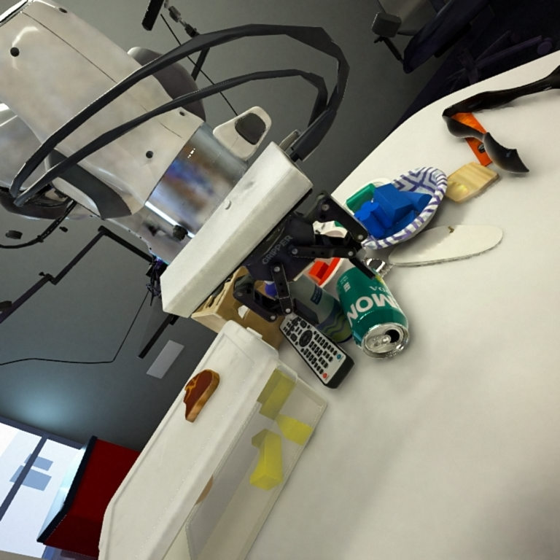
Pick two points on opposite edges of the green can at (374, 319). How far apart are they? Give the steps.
Physical span ~ 12.1 cm
Edges: (345, 272), (395, 354)
Apparent span = sqrt((395 - 345)**2 + (354 - 272)**2) = 96 px
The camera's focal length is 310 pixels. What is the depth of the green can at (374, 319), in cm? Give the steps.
Depth = focal length * physical span / apparent span = 310 * 12.1 / 96 = 39.1 cm
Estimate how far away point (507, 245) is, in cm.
32.8
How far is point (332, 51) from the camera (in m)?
0.154
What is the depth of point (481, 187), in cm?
39.5
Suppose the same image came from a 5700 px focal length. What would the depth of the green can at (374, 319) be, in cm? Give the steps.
Depth = focal length * physical span / apparent span = 5700 * 12.1 / 96 = 718.4 cm
